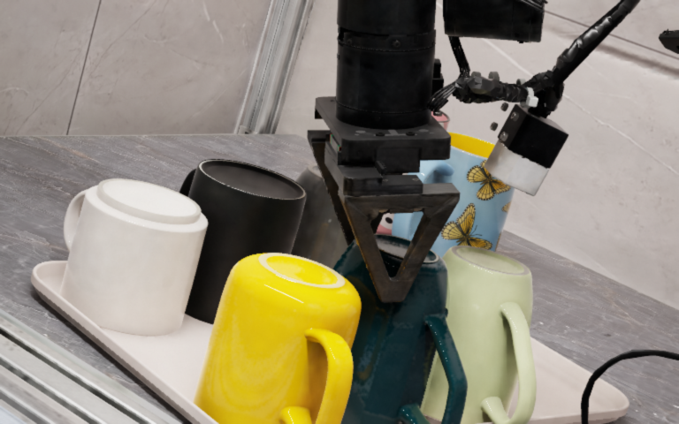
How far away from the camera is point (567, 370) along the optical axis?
1.15m

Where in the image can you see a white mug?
(113, 256)

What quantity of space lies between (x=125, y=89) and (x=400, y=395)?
0.76m

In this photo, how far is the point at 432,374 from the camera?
967 millimetres

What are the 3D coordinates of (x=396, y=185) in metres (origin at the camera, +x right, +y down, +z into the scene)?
(0.032, -0.015, 0.860)

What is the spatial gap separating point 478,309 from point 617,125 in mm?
600

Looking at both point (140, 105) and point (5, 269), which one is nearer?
point (5, 269)

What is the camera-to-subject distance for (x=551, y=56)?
5.144 feet

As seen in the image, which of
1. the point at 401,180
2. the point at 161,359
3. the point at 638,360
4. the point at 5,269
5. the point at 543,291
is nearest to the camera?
the point at 401,180

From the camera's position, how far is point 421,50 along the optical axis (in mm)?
884

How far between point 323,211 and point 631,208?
523mm

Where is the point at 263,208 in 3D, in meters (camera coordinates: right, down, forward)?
(-0.052, -0.002, 1.030)

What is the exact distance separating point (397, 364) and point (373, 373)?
1.6cm

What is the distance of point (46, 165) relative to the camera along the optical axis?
1.32 m

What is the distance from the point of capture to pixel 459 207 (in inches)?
51.28

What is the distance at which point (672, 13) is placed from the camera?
1.49m

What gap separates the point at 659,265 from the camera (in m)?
1.50

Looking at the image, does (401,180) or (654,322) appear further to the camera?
(654,322)
